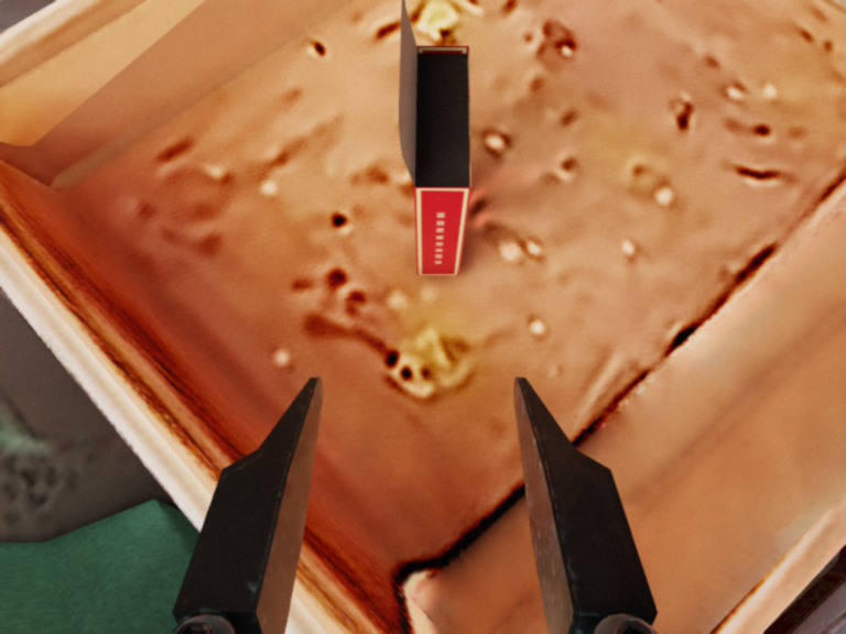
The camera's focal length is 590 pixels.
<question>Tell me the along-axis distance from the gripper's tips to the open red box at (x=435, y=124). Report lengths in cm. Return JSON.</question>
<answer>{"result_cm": 10}</answer>
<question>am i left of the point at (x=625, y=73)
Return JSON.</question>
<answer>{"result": true}</answer>
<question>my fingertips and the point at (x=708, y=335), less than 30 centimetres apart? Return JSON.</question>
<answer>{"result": true}</answer>
